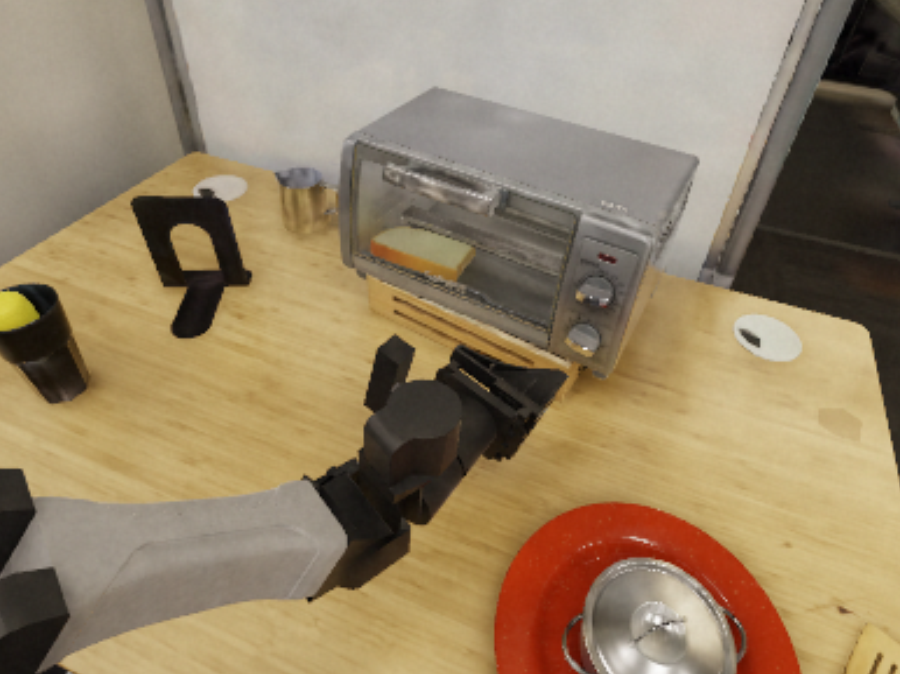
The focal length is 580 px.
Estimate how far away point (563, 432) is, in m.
0.683
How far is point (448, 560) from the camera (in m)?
0.562
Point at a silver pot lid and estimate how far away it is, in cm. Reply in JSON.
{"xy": [626, 628], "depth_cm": 46.8}
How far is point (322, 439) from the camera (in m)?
0.658
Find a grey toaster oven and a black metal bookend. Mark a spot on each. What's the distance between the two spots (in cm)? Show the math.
Grey toaster oven: at (446, 164), depth ≈ 65.4 cm
Black metal bookend: at (199, 320), depth ≈ 78.6 cm
Gap across the image ≈ 38.7 cm
Depth gap = 78.6 - 65.4 = 13.2 cm
Distance = √(gap across the image² + depth gap²) = √(38.7² + 13.2²) = 40.9 cm
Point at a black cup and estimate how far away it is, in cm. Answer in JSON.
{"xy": [33, 355], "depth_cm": 61.3}
